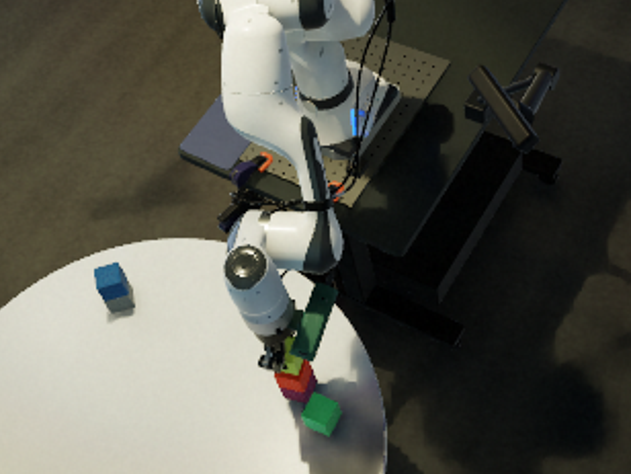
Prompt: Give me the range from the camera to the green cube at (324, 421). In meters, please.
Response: 1.84

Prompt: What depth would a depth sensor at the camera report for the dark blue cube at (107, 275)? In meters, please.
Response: 2.04

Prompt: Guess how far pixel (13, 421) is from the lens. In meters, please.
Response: 2.02

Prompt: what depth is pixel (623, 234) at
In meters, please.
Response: 2.83

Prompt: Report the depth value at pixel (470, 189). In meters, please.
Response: 2.78

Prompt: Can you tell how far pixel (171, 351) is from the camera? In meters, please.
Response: 2.04

